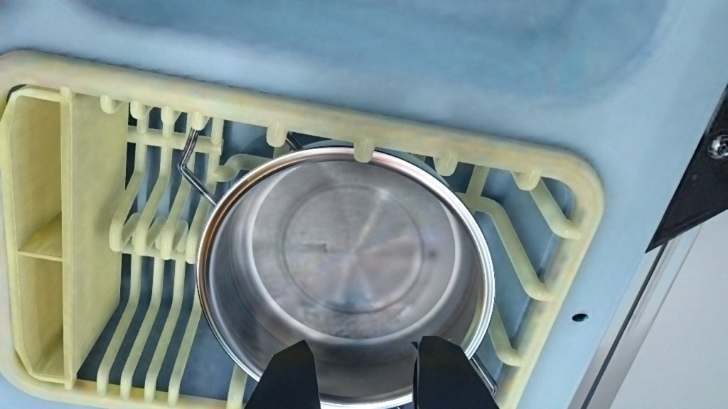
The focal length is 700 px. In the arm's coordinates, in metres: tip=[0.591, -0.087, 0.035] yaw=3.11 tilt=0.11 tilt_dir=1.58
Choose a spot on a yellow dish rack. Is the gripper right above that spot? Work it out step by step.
Yellow dish rack: pixel (84, 99)
Where the gripper would land: (360, 179)
Gap right in the picture: about -0.079 m
Gap up in the picture: about 0.044 m
Picture right, in the arm's axes = (cos(yaw), sin(yaw)) = (cos(3.11), sin(3.11)) = (-1.000, 0.032)
Picture up, in the arm's axes = (-sin(yaw), cos(yaw)) = (-0.032, -1.000)
Move = gap right * picture right + gap up * picture up = -0.079 * (-1.000, 0.032) + 0.044 * (-0.032, -1.000) = (0.078, -0.047) m
New position = tip + move = (0.591, -0.087) + (0.078, -0.047) = (0.669, -0.134) m
Length of the move = sqrt(0.078^2 + (-0.047)^2) = 0.091 m
Lined up (within 0.02 m)? 0.091 >= 0.02, so no
